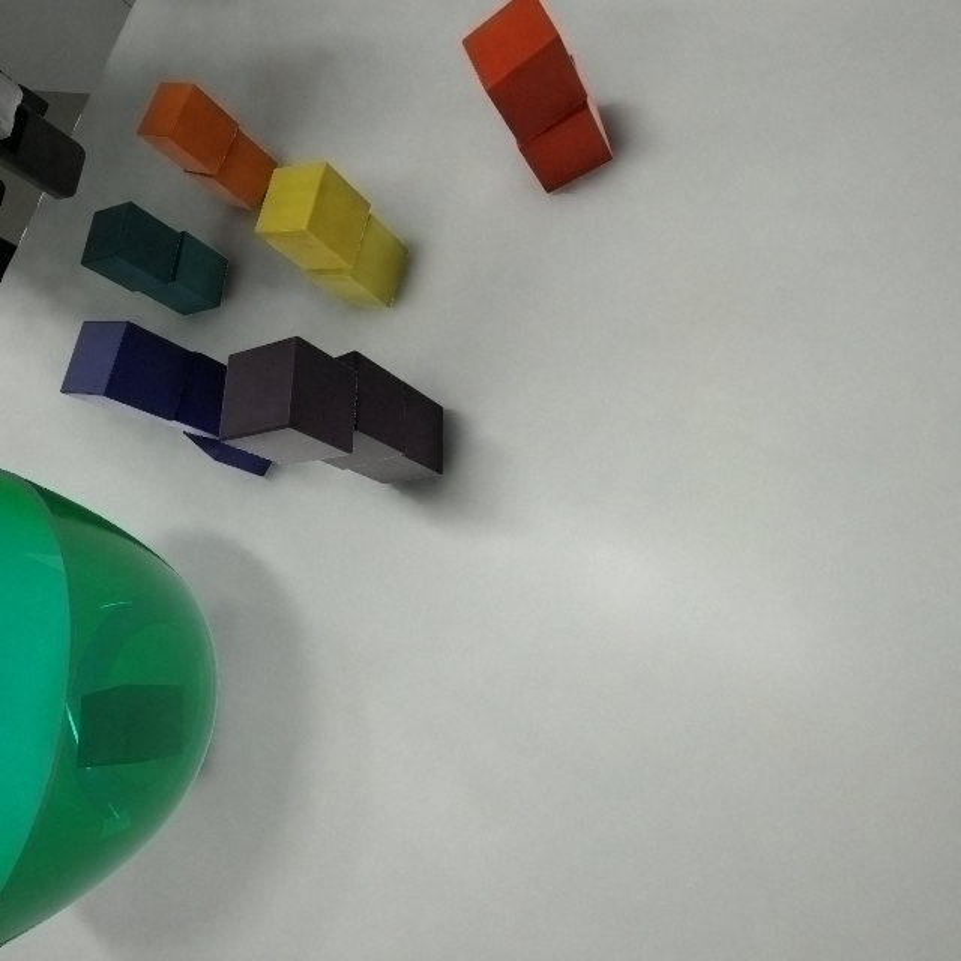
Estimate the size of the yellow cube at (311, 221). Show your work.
Physical span ~ 3.9 cm
Endpoints: (298, 265), (330, 164)
Span in pixels = sqrt((330 - 298)**2 + (265 - 164)**2) = 106 px
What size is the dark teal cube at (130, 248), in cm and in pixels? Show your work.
Physical span ~ 3.5 cm
Endpoints: (113, 282), (150, 214)
Span in pixels = sqrt((150 - 113)**2 + (282 - 214)**2) = 77 px
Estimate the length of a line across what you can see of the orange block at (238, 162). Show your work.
Physical span ~ 3.2 cm
Endpoints: (215, 195), (254, 142)
Span in pixels = sqrt((254 - 215)**2 + (195 - 142)**2) = 66 px
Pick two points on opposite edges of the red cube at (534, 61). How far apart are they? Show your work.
Physical span ~ 2.6 cm
Endpoints: (485, 91), (564, 44)
Span in pixels = sqrt((564 - 485)**2 + (91 - 44)**2) = 92 px
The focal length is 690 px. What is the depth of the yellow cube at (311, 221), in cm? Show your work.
Depth = focal length * physical span / span in pixels = 690 * 3.9 / 106 = 25.4 cm
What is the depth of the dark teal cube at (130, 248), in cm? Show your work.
Depth = focal length * physical span / span in pixels = 690 * 3.5 / 77 = 31.4 cm
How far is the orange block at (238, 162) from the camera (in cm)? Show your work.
Depth = focal length * physical span / span in pixels = 690 * 3.2 / 66 = 33.5 cm
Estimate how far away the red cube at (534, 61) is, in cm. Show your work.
Depth = focal length * physical span / span in pixels = 690 * 2.6 / 92 = 19.5 cm
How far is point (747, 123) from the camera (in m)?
0.219
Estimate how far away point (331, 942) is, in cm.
21.6
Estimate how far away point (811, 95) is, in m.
0.211
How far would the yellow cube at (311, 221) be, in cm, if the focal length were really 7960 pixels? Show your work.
Depth = focal length * physical span / span in pixels = 7960 * 3.9 / 106 = 292.9 cm
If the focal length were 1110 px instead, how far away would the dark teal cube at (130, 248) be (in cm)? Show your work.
Depth = focal length * physical span / span in pixels = 1110 * 3.5 / 77 = 50.5 cm
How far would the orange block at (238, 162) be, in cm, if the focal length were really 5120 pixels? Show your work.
Depth = focal length * physical span / span in pixels = 5120 * 3.2 / 66 = 248.2 cm
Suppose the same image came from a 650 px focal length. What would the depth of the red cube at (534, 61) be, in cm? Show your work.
Depth = focal length * physical span / span in pixels = 650 * 2.6 / 92 = 18.4 cm
